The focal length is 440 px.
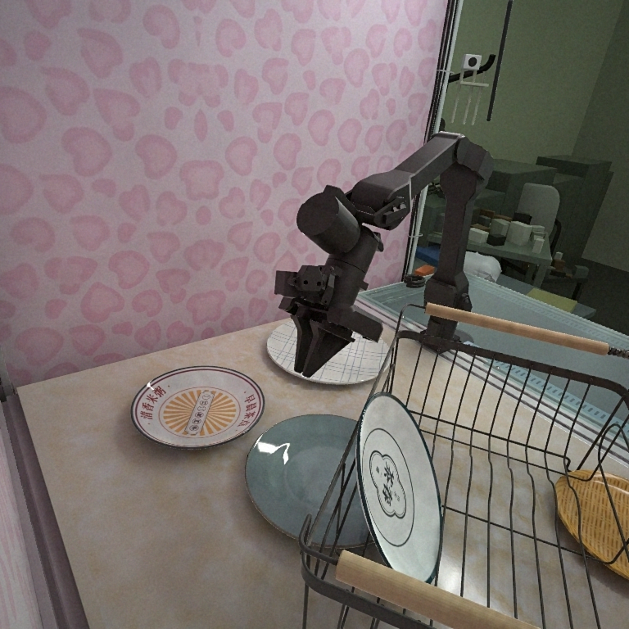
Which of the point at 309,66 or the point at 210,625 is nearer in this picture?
the point at 210,625

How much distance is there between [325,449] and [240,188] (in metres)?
0.539

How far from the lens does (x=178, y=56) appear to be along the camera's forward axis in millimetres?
715

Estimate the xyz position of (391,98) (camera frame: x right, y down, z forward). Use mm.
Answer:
(181, -509, 1029)

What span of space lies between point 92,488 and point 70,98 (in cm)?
55.2

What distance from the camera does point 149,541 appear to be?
49.1 centimetres

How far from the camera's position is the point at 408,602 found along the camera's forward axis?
0.262 m

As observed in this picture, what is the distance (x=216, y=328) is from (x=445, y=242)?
1.706 ft

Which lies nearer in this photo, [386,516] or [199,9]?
[386,516]

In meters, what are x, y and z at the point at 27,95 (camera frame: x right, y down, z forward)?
(-0.402, -0.307, 0.611)

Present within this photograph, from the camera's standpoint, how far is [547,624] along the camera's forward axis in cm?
45.2

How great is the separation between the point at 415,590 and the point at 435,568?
24.1 cm

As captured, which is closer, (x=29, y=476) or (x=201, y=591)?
(x=201, y=591)

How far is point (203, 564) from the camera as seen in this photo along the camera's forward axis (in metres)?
0.473

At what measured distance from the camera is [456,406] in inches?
30.37

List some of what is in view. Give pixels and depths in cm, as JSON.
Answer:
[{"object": "white plate", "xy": [208, 411], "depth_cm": 68.6}, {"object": "black wire dish rack", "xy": [453, 613], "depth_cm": 25.5}]

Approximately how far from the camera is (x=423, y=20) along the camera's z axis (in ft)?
3.273

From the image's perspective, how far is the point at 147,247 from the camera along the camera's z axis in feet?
2.648
